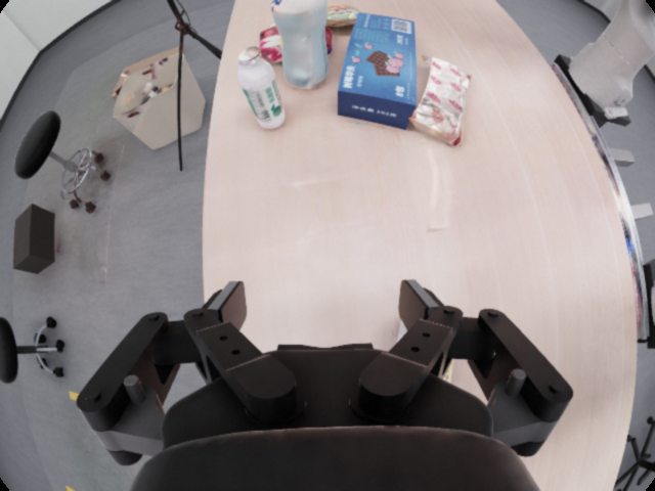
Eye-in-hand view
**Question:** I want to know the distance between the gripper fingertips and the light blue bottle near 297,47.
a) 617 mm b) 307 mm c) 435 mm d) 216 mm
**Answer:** b

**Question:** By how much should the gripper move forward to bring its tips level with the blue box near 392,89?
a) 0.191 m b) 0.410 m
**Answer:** a

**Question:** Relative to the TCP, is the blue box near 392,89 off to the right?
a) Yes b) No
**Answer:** a

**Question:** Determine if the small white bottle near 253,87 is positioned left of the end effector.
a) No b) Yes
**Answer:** b

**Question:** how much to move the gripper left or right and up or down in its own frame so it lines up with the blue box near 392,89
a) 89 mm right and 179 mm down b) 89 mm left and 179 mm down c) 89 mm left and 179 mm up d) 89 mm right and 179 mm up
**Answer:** d

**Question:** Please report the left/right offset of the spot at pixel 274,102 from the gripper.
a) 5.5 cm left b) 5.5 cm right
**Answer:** a

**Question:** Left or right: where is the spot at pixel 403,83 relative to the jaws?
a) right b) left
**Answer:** a

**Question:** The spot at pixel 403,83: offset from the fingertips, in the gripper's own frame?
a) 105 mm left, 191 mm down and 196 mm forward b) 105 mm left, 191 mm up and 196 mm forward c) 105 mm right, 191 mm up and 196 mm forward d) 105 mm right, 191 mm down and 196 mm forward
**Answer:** c

